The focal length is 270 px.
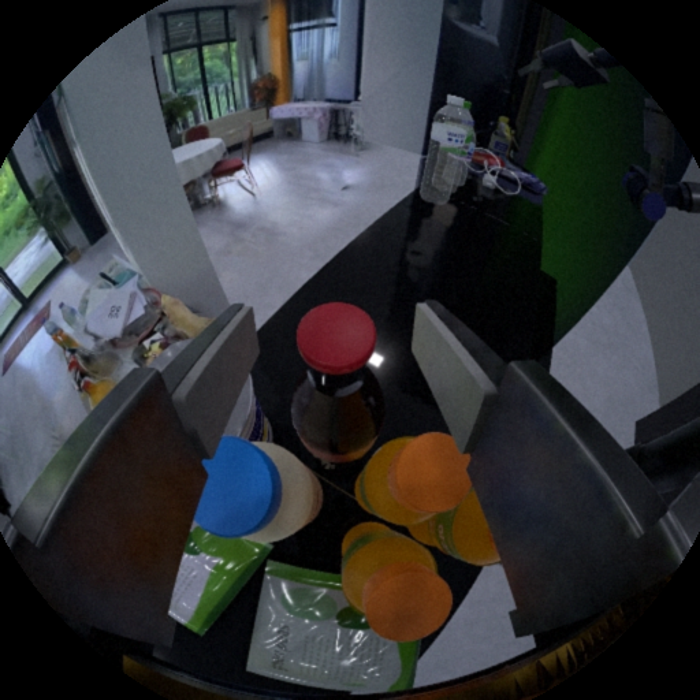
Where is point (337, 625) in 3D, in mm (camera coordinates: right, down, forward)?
(-10, 204, 127)

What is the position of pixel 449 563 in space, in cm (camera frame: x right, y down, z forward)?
(9.2, 19.8, 18.5)

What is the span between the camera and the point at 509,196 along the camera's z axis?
58.4cm

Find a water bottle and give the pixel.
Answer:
[439,185]

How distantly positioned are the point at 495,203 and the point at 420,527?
0.70 meters

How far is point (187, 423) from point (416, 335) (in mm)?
70

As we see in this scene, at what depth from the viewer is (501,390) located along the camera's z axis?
0.140 ft

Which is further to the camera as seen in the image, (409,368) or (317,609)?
(409,368)

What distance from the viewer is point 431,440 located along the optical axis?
97mm

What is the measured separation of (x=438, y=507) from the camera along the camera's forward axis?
8.4cm

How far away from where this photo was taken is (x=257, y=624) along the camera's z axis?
0.431 feet

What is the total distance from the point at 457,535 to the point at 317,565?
148 millimetres

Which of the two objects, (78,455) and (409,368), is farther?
(409,368)

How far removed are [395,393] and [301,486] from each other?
0.17 m

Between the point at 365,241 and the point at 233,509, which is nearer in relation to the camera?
the point at 233,509

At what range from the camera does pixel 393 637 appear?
0.184 ft

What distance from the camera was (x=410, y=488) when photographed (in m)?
0.09

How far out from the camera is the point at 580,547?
0.02 metres

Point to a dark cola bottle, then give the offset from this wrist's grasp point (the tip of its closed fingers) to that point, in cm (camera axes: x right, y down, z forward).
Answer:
(349, 401), offset (0.5, 2.9, 2.4)
